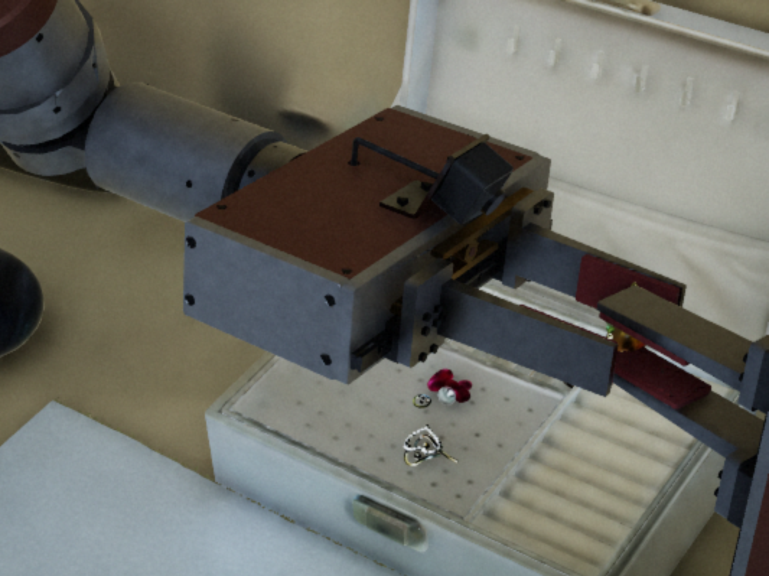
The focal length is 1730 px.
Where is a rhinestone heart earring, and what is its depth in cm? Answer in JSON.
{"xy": [416, 448], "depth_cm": 85.6}
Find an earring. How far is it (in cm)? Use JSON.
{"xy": [453, 391], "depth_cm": 88.2}
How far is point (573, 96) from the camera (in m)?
0.92
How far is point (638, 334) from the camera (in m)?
0.65
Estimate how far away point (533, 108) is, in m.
0.93
